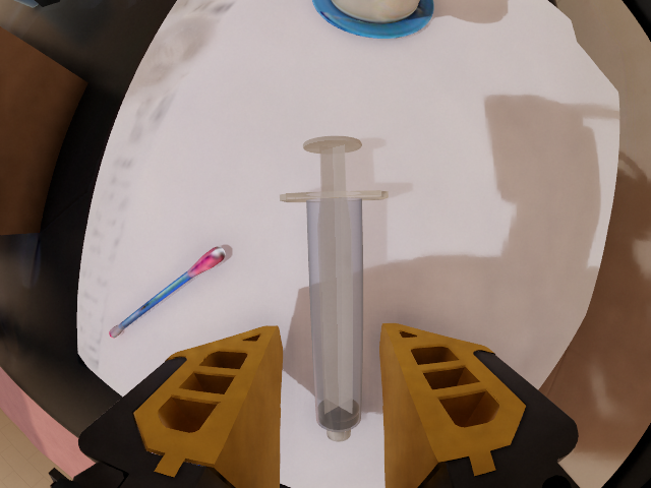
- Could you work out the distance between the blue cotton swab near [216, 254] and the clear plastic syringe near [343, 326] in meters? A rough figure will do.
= 0.05
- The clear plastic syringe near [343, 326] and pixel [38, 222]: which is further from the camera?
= pixel [38, 222]
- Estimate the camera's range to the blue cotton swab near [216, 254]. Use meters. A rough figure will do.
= 0.10
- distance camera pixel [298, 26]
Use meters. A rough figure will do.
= 0.09
